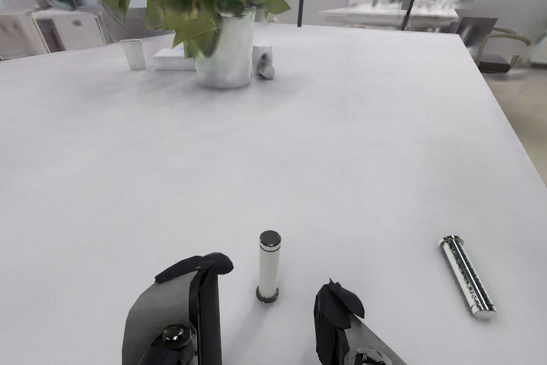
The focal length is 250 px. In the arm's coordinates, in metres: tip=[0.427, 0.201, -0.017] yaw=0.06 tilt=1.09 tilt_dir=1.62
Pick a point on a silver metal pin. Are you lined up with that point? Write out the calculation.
Silver metal pin: pixel (272, 255)
Going straight down, the gripper lands at: (266, 339)
Offset right in the picture ≈ 0.002 m
Offset up in the picture ≈ 0.023 m
Picture right, in the arm's axes = (cos(yaw), sin(yaw)) = (cos(0.06), sin(0.06)) = (0.998, 0.060)
Picture up, in the arm's axes = (-sin(yaw), cos(yaw)) = (-0.060, 0.998)
Move = offset right × picture right + offset up × picture up = 0.002 × (0.998, 0.060) + 0.023 × (-0.060, 0.998) = (0.001, 0.023) m
Goal = tip + move = (0.427, 0.201) + (0.001, 0.023) = (0.428, 0.224) m
Distance to move = √(0.001² + 0.023²) = 0.023 m
Lined up (within 0.02 m)? 0.023 ≥ 0.02, so no
